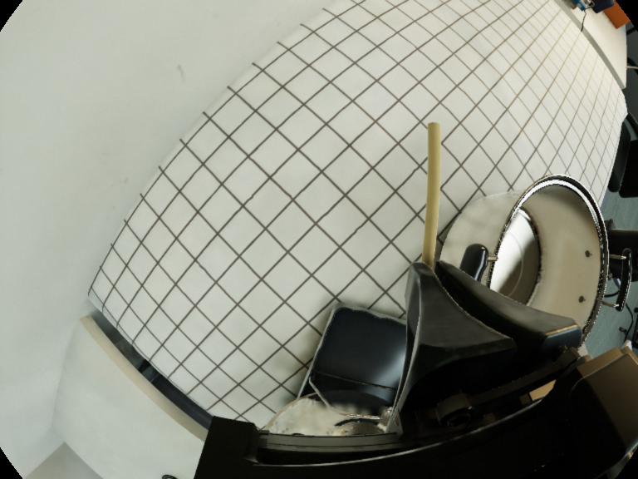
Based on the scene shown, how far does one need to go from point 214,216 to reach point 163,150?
0.115 meters

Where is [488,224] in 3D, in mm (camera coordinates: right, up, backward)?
(166, 15, -220)

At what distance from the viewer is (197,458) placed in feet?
1.098

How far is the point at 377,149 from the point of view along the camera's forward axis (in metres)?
0.301

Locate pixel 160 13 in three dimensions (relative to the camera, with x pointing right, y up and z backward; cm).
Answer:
(-13.0, 18.6, -13.0)

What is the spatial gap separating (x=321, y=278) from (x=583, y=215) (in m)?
0.343

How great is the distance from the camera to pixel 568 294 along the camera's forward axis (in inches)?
9.46

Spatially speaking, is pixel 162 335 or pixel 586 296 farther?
pixel 162 335

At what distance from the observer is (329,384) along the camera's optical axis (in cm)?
31.7

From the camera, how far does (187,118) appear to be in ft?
0.918

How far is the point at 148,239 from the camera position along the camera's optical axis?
0.307 m

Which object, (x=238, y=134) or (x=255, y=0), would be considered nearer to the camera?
(x=255, y=0)

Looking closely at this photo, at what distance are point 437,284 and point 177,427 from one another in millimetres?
490

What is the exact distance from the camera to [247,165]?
303 millimetres

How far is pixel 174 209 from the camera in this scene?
0.306 metres

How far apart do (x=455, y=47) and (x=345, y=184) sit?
0.956ft

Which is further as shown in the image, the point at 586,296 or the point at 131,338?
the point at 131,338
